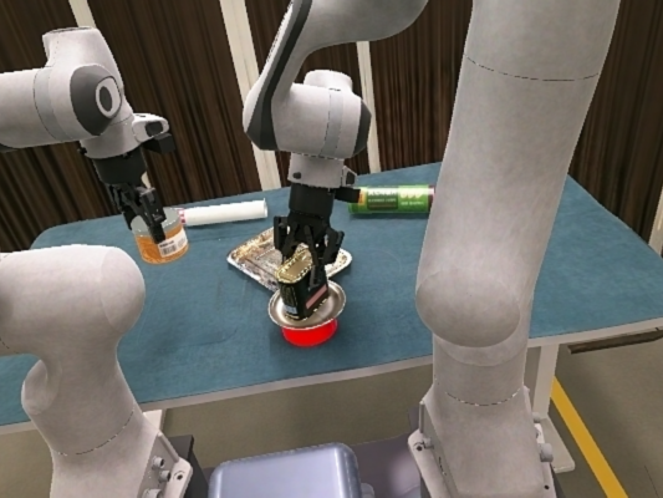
Let me know the depth of the black can seen at column 294, row 303. I need it in mm. -> 884
depth from camera for the spot at pixel column 530, row 135
I need it in mm. -> 414
What's the depth of the spot at pixel column 149, row 101 in this frame? I need it in mm. -> 1624
